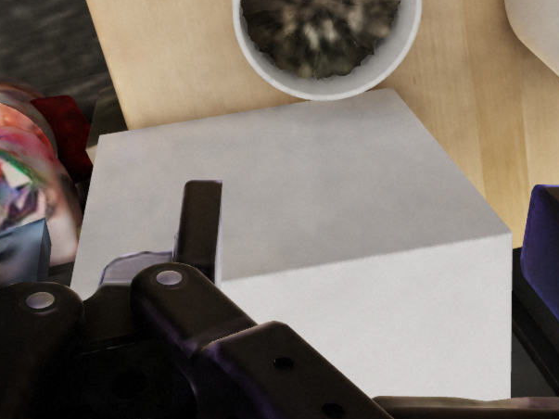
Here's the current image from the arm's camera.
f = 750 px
In the end effector's frame, where vertically is the spot at (407, 346) compared with the gripper's line of pointing? Answer: The spot at (407, 346) is 9.7 cm down.
Euclidean distance, fingertips → the spot at (251, 48)? Answer: The gap is 18.2 cm.
Does the spot at (407, 346) sit on the left-hand side of the gripper in this picture? Answer yes or no. Answer: No
Compute the depth of the spot at (407, 346) in camera coordinates. Answer: Depth: 27.8 cm.
